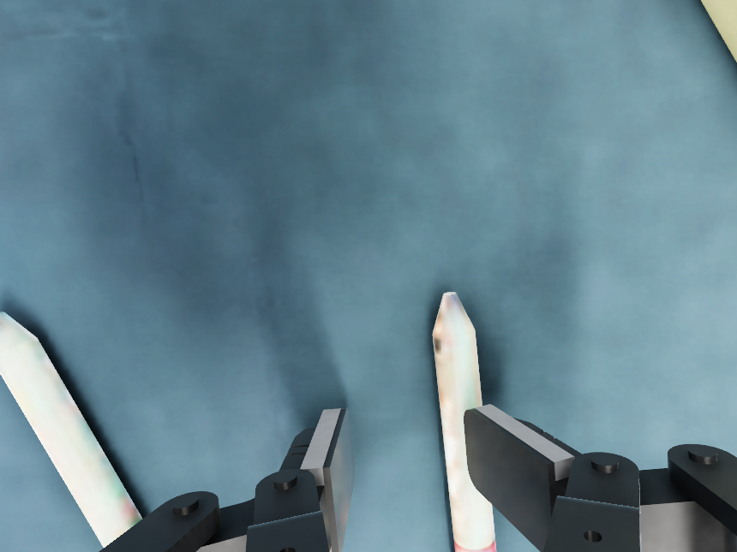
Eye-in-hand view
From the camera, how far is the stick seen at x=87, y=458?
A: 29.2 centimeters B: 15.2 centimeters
B
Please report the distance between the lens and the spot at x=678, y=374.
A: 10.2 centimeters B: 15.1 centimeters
B
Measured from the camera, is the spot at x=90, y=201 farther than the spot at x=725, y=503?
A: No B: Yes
B
